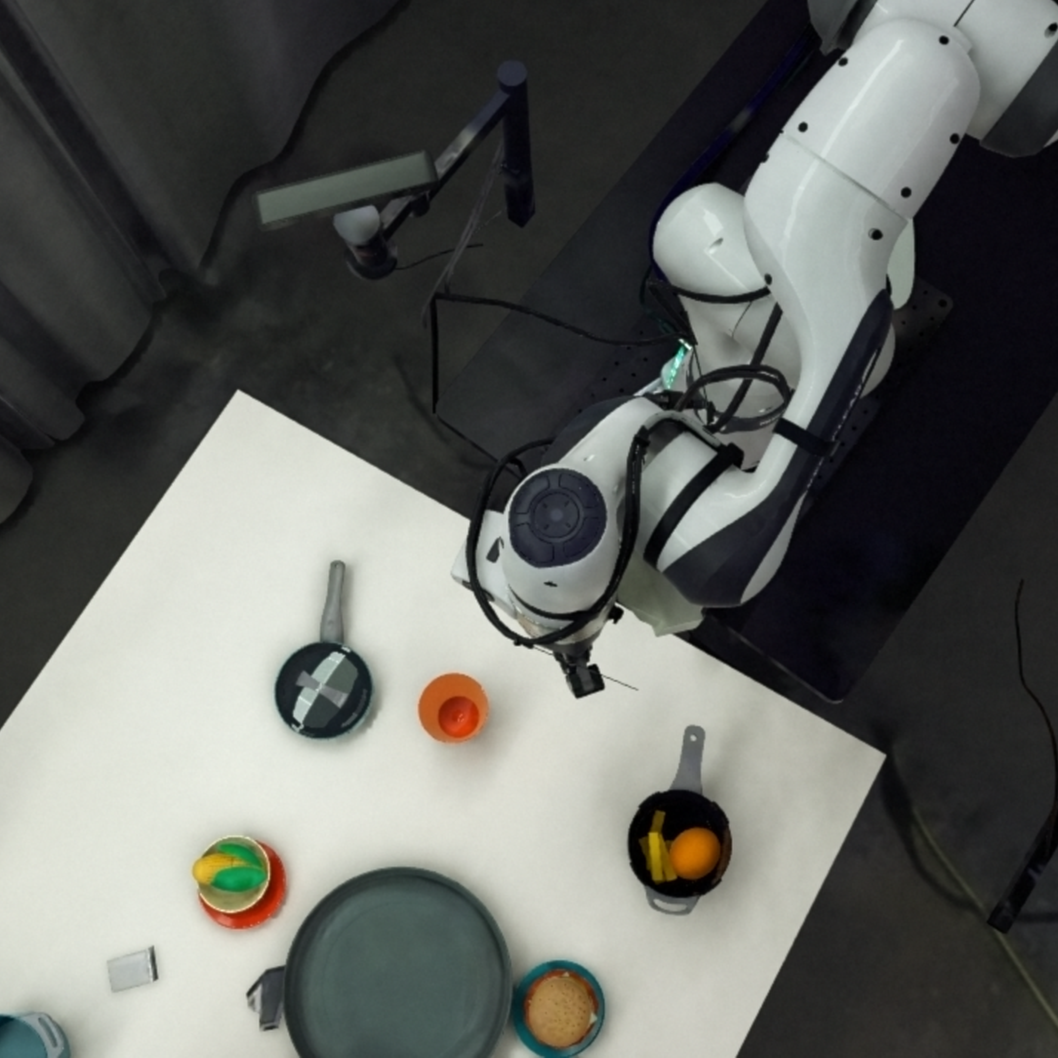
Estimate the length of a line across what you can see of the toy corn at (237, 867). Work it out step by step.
Physical size ≈ 8.0 cm
Edges: (192, 867), (266, 867)
Apparent size = 266 - 192 = 74 px
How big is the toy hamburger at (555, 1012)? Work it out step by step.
Physical size ≈ 6.6 cm
Edges: (529, 1012), (591, 1012)
Apparent size = 591 - 529 = 62 px
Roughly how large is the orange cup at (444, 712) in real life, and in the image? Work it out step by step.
Physical size ≈ 7.9 cm
Edges: (421, 724), (484, 692)
Apparent size = sqrt((484 - 421)^2 + (724 - 692)^2) = 71 px
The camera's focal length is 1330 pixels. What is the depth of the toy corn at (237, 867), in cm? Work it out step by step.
Distance = focal length * physical size / apparent size = 1330 * 8.0 / 74 = 143.8 cm
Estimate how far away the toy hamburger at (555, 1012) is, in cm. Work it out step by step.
Distance = focal length * physical size / apparent size = 1330 * 6.6 / 62 = 141.6 cm
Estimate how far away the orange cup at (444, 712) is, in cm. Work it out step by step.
Distance = focal length * physical size / apparent size = 1330 * 7.9 / 71 = 148.0 cm
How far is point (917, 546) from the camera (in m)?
1.574
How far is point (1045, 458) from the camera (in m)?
2.455
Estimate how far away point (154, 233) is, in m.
2.351
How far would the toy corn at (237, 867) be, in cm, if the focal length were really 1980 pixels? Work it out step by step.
Distance = focal length * physical size / apparent size = 1980 * 8.0 / 74 = 214.1 cm
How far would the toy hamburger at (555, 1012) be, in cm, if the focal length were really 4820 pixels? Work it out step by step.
Distance = focal length * physical size / apparent size = 4820 * 6.6 / 62 = 513.1 cm
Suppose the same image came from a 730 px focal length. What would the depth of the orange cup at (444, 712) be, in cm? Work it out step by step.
Distance = focal length * physical size / apparent size = 730 * 7.9 / 71 = 81.2 cm
